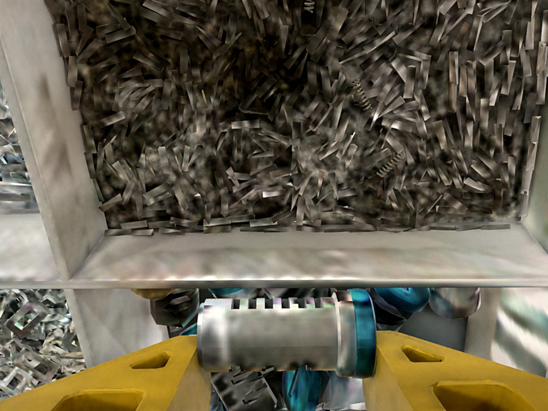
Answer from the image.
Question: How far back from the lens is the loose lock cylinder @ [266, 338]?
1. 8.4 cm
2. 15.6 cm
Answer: 1

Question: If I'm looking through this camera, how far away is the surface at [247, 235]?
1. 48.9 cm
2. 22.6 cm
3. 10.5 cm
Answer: 3

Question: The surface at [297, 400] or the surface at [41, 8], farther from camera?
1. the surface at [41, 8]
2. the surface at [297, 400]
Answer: 2

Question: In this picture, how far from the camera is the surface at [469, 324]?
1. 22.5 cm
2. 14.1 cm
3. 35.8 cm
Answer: 2

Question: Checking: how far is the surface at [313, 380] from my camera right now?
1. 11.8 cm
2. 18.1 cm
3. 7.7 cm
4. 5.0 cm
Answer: 1

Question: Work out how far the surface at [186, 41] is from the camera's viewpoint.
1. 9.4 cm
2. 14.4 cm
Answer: 1

